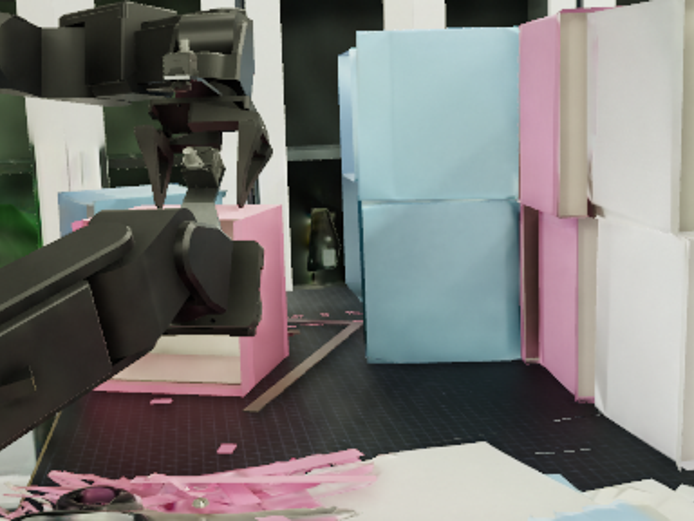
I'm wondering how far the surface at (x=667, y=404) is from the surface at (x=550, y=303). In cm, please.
21.6 cm
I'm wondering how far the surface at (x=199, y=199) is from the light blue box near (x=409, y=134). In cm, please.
25.3 cm
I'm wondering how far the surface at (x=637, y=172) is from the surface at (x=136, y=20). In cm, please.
65.0 cm
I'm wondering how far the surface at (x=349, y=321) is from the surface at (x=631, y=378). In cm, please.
46.0 cm
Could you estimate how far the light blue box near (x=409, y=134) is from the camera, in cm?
88.9 cm
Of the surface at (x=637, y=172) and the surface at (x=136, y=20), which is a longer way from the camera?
The surface at (x=136, y=20)
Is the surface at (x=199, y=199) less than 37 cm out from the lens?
No
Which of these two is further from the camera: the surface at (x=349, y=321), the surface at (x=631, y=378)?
The surface at (x=349, y=321)
